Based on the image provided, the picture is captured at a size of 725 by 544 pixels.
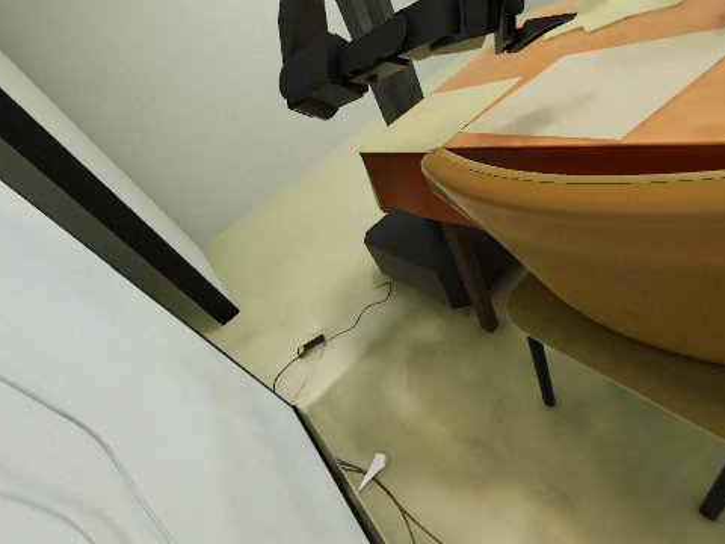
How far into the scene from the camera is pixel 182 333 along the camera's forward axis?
804 millimetres

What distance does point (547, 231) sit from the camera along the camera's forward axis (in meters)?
0.249

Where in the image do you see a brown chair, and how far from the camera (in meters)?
(709, 307), 0.253 meters

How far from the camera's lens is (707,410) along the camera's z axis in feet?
1.215

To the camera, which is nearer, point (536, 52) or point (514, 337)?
point (536, 52)

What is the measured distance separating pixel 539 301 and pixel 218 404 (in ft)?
2.189

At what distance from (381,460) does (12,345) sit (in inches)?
35.51

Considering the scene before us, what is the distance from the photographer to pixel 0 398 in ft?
0.951

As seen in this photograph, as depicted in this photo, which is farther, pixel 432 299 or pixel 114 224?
pixel 114 224

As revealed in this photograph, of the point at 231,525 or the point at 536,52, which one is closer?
the point at 231,525

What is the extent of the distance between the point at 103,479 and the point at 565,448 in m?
0.928

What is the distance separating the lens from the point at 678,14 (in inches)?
20.27

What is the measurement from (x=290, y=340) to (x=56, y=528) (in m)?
1.379

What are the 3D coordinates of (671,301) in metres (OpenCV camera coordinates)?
(0.275, 0.026, 0.269)

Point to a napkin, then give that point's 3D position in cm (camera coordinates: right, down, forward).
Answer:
(564,98), at (32.0, -27.2, 48.4)

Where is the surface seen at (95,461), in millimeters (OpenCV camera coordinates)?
(-258, 185, 318)

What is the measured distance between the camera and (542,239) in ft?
0.884

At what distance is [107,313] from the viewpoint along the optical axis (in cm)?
56.9

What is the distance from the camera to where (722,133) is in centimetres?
29.0
